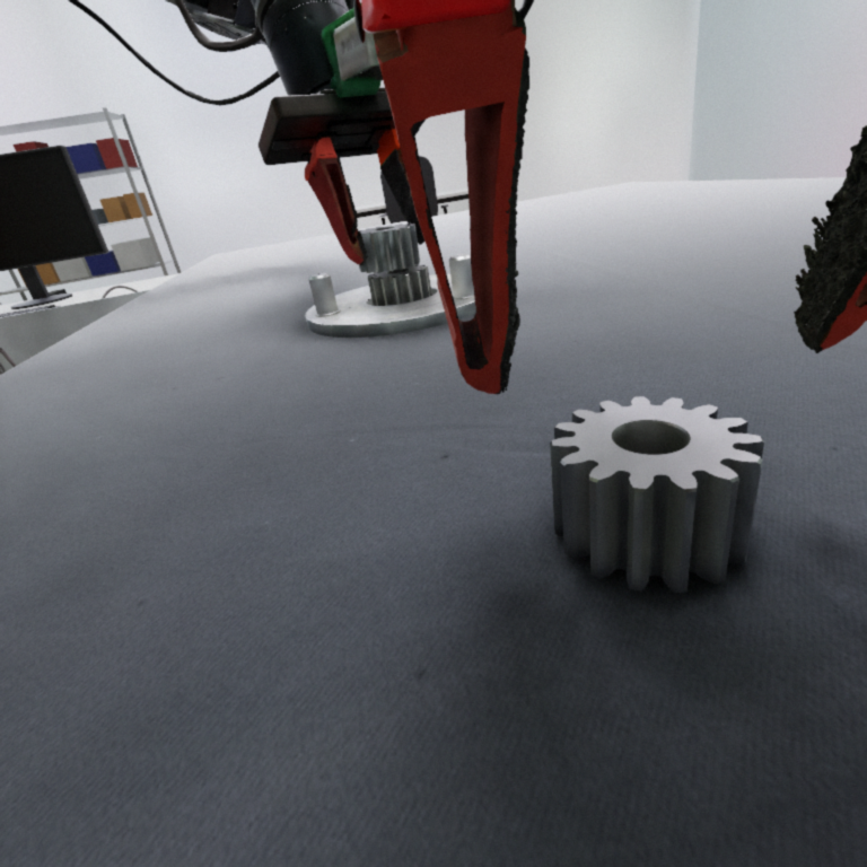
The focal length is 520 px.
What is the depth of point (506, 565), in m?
0.120
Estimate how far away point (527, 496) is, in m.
0.143
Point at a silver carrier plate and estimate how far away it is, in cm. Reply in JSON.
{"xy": [338, 323], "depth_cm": 32.2}
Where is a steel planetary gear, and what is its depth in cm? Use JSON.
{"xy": [396, 250], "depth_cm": 33.8}
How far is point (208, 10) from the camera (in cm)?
52.9
